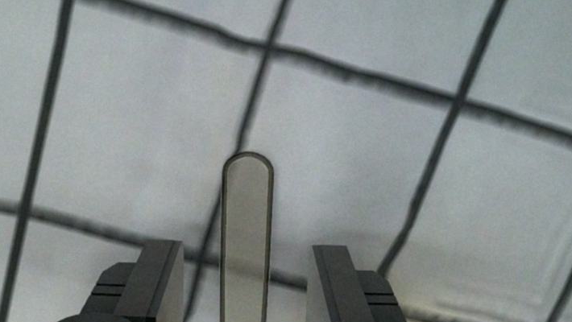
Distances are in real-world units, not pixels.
- So how far is the spot at (233,7) from the spot at (415,74)?
- 3.7 cm
- Can you tell how far the spot at (274,154) is from the camera?
- 16.0 cm
- Depth estimate for the spot at (491,146), please.
- 16.1 cm
- How far back from the lens is the spot at (550,21)?
- 15.1 cm
- How far does the spot at (85,144) lie from the point of view of this shot?
- 15.8 cm
- Need depth of the spot at (286,206) from the camera.
- 16.5 cm
